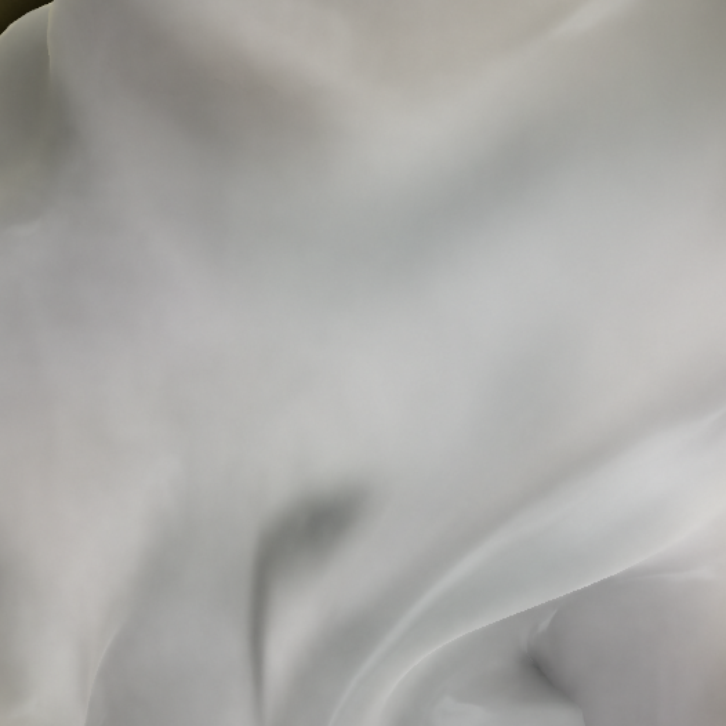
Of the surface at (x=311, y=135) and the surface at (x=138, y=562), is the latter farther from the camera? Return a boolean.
True

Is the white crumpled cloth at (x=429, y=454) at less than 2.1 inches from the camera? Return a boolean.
False

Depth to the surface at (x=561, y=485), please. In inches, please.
The estimated depth of the surface at (x=561, y=485) from the camera is 3.9 inches.

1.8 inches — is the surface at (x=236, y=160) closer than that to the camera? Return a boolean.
False

